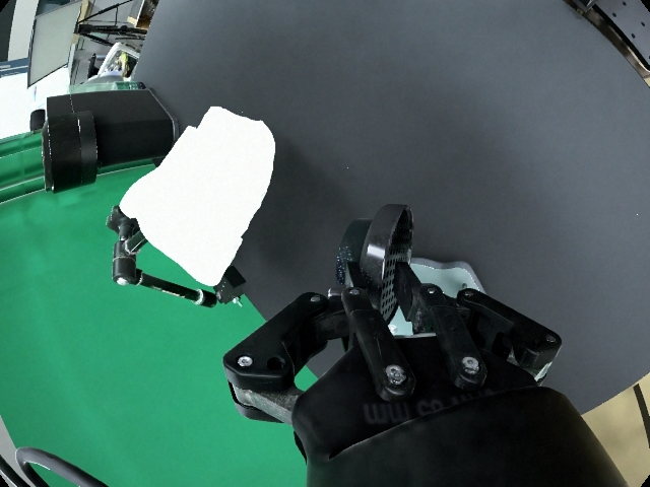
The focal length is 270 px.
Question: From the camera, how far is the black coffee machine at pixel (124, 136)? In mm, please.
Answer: Maybe 410 mm.

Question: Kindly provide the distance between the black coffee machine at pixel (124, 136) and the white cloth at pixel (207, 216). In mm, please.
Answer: Close to 394 mm.

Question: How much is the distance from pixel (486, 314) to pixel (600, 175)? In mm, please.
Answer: 245 mm

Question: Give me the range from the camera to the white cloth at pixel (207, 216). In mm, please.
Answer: 222 mm or so.

